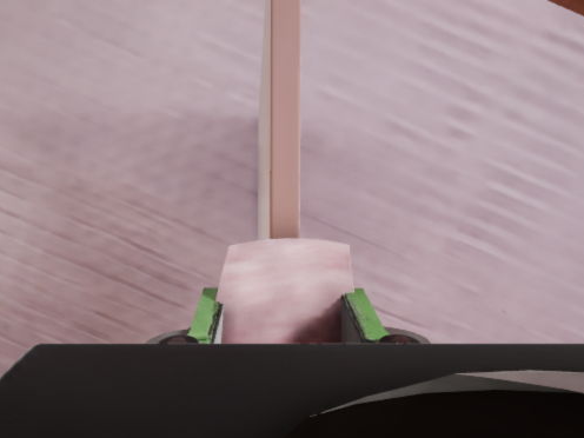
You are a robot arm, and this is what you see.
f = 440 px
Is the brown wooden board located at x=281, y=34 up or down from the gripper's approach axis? Up.
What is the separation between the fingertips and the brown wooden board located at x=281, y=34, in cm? Approximately 10.1cm.
